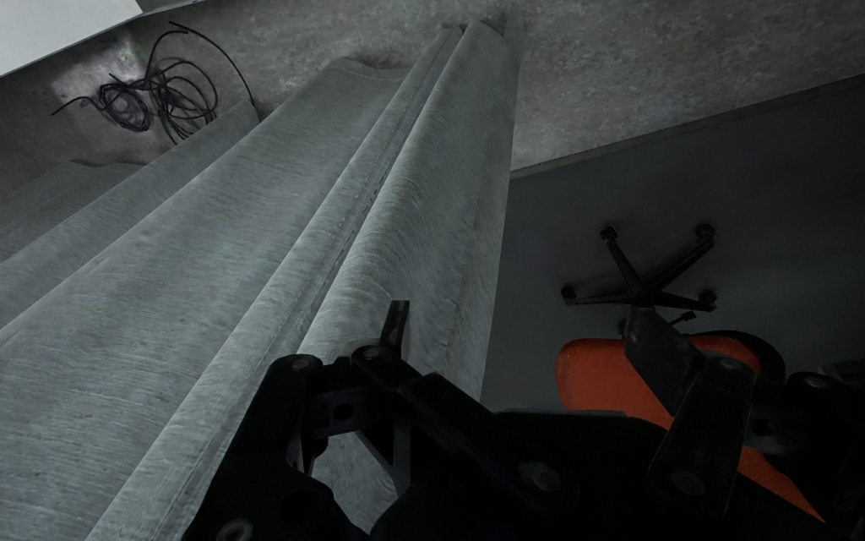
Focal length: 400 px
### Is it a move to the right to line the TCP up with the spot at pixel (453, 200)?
no

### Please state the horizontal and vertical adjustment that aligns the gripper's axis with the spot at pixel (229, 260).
left 29.2 cm; down 8.4 cm

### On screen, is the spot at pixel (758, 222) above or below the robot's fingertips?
above

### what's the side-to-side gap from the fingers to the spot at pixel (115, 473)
left 28.1 cm

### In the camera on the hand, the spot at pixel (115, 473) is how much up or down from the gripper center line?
down 17.9 cm

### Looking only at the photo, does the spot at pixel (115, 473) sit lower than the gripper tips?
yes

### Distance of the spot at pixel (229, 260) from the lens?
49.4 cm

